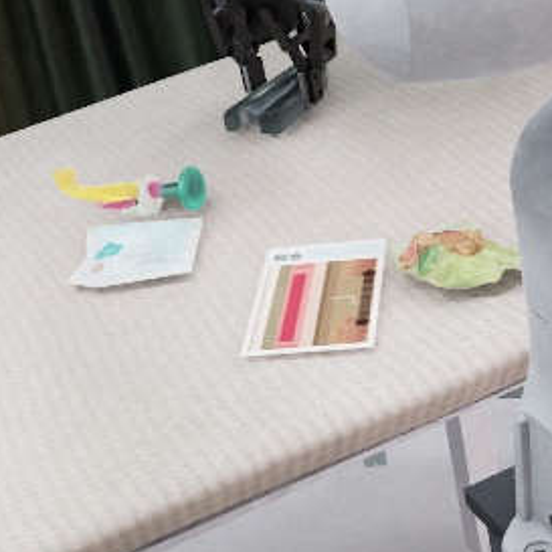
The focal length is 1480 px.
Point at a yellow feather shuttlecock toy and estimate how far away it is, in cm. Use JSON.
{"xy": [185, 191], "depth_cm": 120.0}
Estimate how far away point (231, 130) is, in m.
1.34
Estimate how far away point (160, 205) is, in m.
1.24
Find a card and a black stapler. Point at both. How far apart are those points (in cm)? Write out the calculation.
Card: pixel (338, 296), depth ≈ 105.5 cm
Black stapler: pixel (259, 110), depth ≈ 132.5 cm
Difference in the image plane ≈ 14.9 cm
Depth difference = 132.5 - 105.5 = 27.0 cm
Distance = sqrt(difference in the image plane^2 + depth difference^2) = sqrt(14.9^2 + 27.0^2) = 30.8 cm
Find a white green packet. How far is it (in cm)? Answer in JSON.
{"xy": [118, 261], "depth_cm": 114.4}
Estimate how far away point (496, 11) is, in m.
0.61
